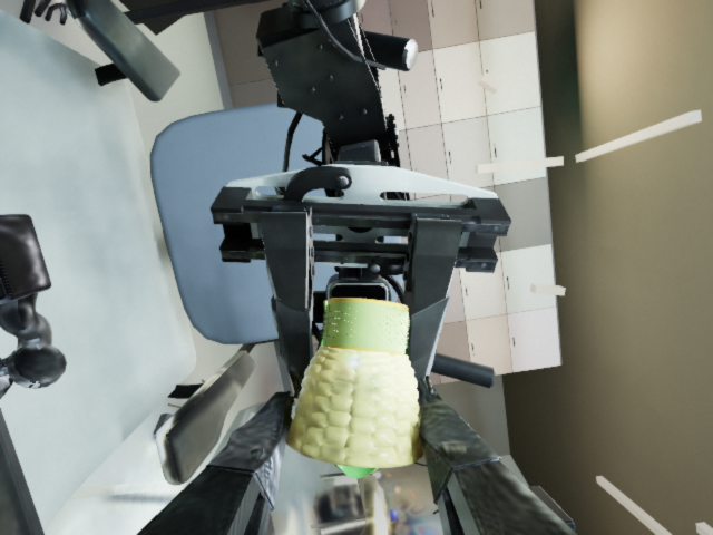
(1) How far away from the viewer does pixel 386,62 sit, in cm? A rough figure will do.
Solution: 32 centimeters
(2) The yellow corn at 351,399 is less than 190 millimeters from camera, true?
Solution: yes
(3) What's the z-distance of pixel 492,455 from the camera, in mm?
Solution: 87 millimeters
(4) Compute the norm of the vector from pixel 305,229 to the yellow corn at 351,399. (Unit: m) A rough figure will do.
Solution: 0.08 meters
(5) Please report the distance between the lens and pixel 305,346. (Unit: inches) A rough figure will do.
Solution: 5 inches
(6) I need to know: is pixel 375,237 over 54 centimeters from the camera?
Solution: no
